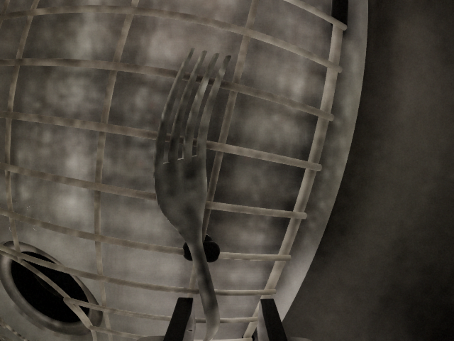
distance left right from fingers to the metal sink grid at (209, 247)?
Something like 8 millimeters left.
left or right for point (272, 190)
Right for point (272, 190).
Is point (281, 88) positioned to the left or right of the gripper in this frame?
It's right for point (281, 88).
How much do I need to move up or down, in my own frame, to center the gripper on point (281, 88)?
Just 113 millimeters up.
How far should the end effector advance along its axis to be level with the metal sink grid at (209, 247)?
About 15 millimeters, forward only.
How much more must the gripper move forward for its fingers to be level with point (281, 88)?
I'd say 30 millimeters.
